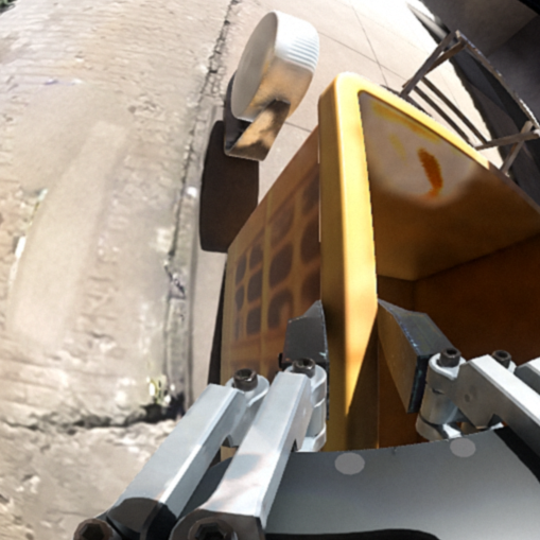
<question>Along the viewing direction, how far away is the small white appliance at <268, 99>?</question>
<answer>Approximately 13 inches.</answer>
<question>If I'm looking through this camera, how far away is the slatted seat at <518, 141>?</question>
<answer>The slatted seat at <518, 141> sits about 25 inches away.</answer>
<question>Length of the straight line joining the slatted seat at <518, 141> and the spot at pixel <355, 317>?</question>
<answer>Somewhere around 38 inches.</answer>
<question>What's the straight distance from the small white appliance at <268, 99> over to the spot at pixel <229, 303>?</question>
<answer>They're about 10 inches apart.</answer>
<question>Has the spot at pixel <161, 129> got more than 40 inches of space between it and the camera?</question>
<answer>no</answer>
